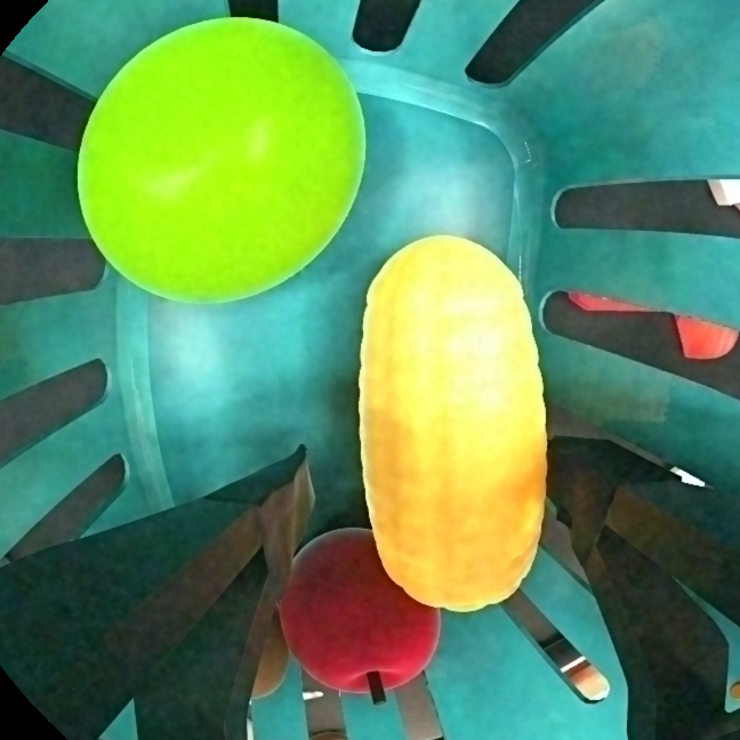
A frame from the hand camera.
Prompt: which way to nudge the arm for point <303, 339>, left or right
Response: Hmm, left.

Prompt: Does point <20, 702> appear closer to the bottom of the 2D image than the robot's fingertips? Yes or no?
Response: Yes.

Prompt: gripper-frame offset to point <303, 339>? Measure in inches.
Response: The gripper should go 1.3 in to the left, 1.0 in up and 0.8 in forward.

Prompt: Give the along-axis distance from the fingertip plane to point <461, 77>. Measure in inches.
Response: 1.0 in from the fingertips.

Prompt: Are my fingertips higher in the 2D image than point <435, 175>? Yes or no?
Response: No.

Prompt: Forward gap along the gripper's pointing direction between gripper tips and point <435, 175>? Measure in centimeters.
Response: 3.0 cm along the approach axis.

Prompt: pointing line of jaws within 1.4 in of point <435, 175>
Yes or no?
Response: No.

